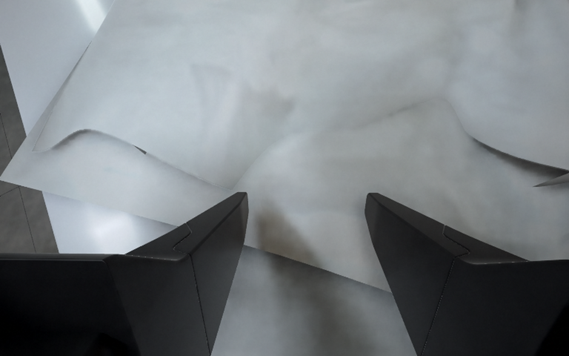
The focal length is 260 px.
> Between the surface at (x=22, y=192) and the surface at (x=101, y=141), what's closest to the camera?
the surface at (x=101, y=141)
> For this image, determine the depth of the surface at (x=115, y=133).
12.9 centimetres
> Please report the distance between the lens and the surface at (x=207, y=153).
12.3 centimetres
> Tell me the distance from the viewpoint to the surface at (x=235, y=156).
12.7 centimetres
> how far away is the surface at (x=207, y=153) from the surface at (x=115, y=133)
4.9 centimetres
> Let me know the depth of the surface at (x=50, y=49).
17.1 centimetres
